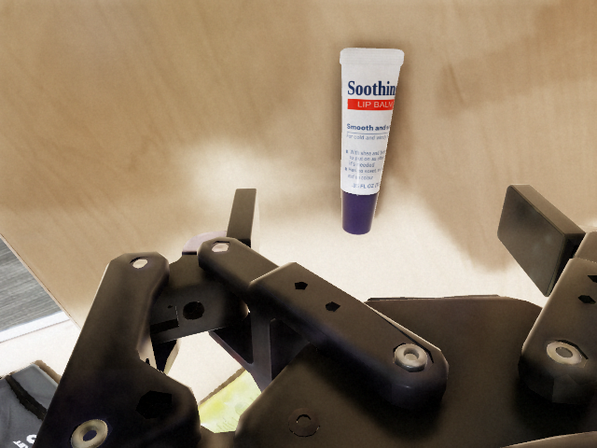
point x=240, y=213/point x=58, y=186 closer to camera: point x=240, y=213
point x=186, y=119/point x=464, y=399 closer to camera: point x=464, y=399
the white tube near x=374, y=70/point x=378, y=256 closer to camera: the white tube near x=374, y=70
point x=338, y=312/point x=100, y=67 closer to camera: point x=338, y=312
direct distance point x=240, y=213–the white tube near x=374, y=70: 10 cm
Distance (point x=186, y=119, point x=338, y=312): 15 cm
